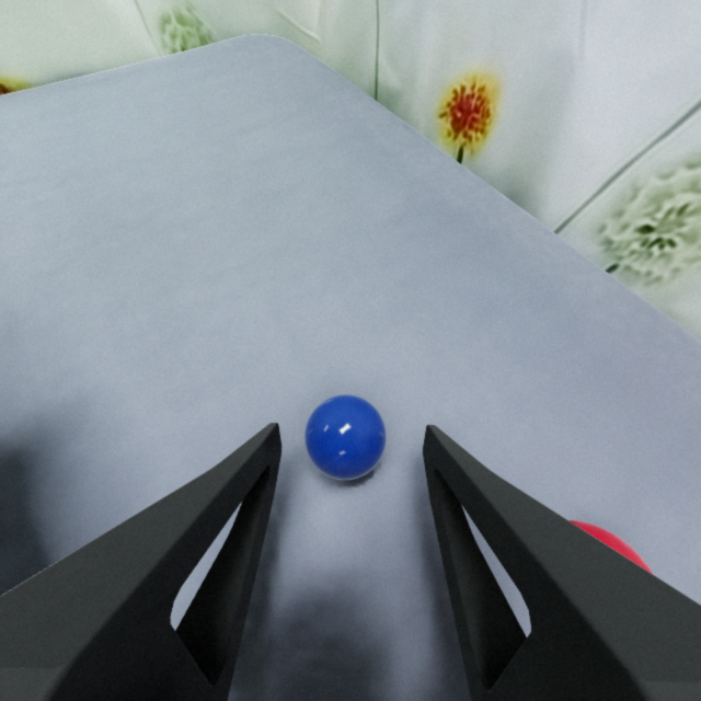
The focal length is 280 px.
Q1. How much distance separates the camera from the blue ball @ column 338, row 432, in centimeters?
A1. 10.4

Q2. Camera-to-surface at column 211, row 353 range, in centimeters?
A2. 15.6

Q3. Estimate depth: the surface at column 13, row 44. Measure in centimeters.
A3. 26.0

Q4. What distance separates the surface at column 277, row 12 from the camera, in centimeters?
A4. 34.1

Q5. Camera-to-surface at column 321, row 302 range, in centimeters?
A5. 17.0

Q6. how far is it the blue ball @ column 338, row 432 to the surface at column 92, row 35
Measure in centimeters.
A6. 46.4

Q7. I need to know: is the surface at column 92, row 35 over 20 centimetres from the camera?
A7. Yes.

